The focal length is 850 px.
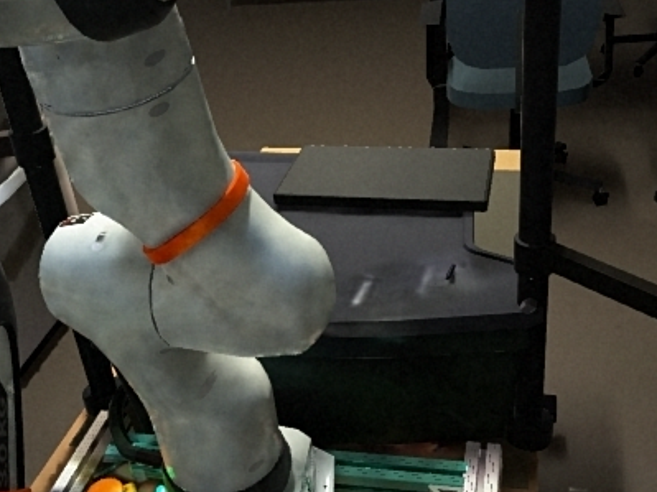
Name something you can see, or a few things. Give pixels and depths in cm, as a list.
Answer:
- dark grey rectangular slab (379, 180): 119.7 cm

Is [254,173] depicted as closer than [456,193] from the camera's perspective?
No

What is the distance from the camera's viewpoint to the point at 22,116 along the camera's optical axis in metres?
0.95

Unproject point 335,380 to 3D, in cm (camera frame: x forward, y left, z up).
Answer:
(100.3, -0.8, -15.9)

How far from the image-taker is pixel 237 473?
0.76 meters

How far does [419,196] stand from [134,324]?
551mm

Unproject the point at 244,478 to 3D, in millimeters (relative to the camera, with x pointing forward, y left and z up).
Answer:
(765, 75, -208)

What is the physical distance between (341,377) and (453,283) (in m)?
0.17

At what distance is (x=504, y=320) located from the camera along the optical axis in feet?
3.04

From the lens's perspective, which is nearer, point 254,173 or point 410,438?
point 410,438

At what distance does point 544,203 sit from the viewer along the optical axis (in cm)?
86.4

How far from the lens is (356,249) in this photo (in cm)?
108.2

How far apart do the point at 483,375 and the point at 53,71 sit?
625 millimetres

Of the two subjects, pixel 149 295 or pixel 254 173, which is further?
pixel 254 173

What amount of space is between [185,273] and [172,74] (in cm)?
14.7

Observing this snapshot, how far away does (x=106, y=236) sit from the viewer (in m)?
0.69

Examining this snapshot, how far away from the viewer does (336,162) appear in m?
1.26

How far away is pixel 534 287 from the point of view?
916 millimetres
